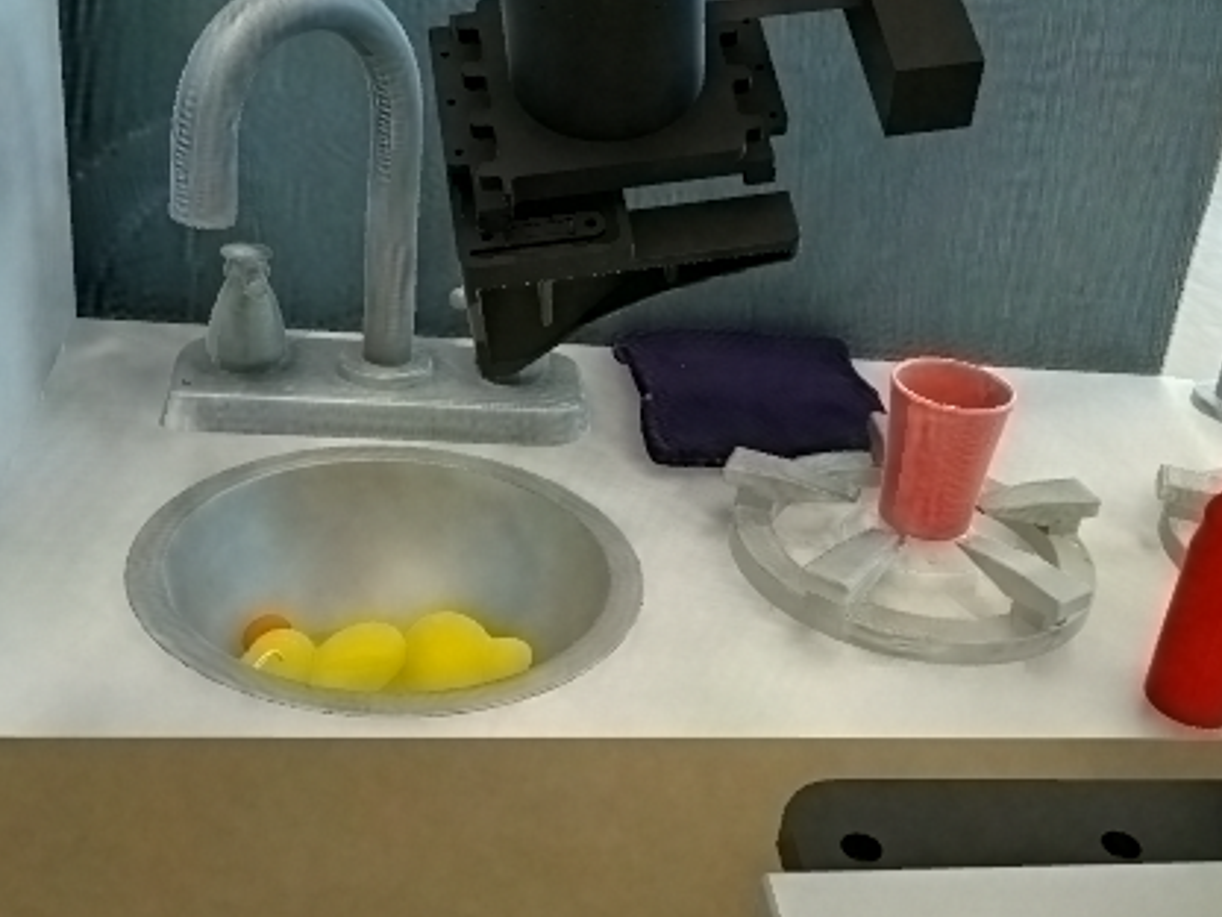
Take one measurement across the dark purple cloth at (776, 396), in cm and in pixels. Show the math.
Real span ≈ 10.3 cm
Opposite edges: (640, 396), (878, 396)
Apparent span = 878 − 640 = 238 px
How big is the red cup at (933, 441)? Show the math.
Real span ≈ 6.5 cm
Opposite edges: (903, 534), (961, 361)
Apparent span = √((961 − 903)² + (534 − 361)²) = 182 px
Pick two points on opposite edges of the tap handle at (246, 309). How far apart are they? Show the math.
Real span ≈ 4.7 cm
Opposite edges: (246, 244), (246, 373)
Apparent span = 373 − 244 = 129 px
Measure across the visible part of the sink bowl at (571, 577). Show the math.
Real span ≈ 16.2 cm
Opposite edges: (123, 580), (643, 580)
Apparent span = 643 − 123 = 520 px
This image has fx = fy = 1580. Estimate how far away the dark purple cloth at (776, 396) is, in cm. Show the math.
Distance from the camera = focal length × real span / apparent span = 1580 × 10.3 / 238 = 68.4 cm
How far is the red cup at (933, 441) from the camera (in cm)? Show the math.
Distance from the camera = focal length × real span / apparent span = 1580 × 6.5 / 182 = 56.4 cm
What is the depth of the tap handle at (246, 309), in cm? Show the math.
Distance from the camera = focal length × real span / apparent span = 1580 × 4.7 / 129 = 57.6 cm
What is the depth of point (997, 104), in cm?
67.5
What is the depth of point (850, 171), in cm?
67.9
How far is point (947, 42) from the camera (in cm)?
43.1
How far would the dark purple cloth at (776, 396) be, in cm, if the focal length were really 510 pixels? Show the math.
Distance from the camera = focal length × real span / apparent span = 510 × 10.3 / 238 = 22.1 cm
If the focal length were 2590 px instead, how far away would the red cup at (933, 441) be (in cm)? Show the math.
Distance from the camera = focal length × real span / apparent span = 2590 × 6.5 / 182 = 92.5 cm
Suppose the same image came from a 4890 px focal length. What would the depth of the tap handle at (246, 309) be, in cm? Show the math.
Distance from the camera = focal length × real span / apparent span = 4890 × 4.7 / 129 = 178.2 cm
